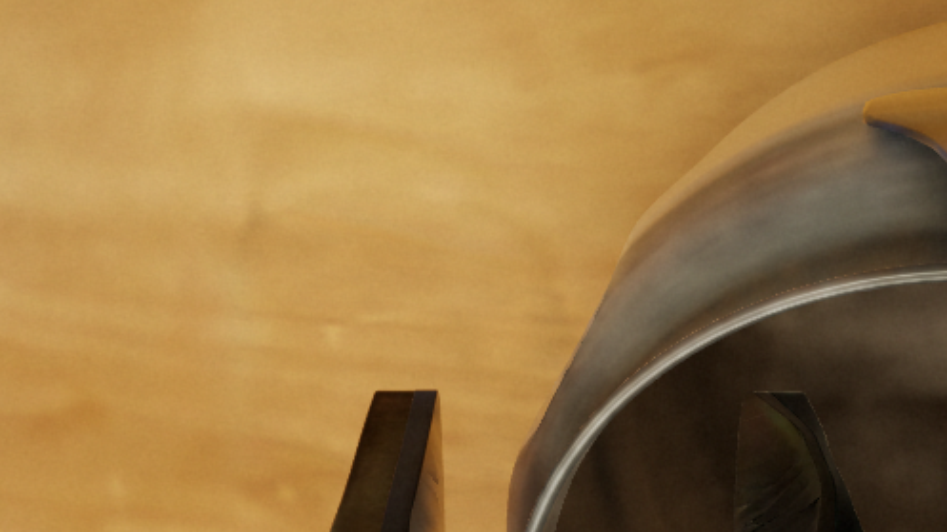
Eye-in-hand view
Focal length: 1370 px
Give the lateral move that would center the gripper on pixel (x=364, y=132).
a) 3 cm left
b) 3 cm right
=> a)
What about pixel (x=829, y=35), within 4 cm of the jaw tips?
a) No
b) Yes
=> a)
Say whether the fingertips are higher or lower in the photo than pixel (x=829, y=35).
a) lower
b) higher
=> a)
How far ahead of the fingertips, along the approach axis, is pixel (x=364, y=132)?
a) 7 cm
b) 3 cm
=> a)
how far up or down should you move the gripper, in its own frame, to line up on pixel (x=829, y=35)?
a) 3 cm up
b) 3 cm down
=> a)
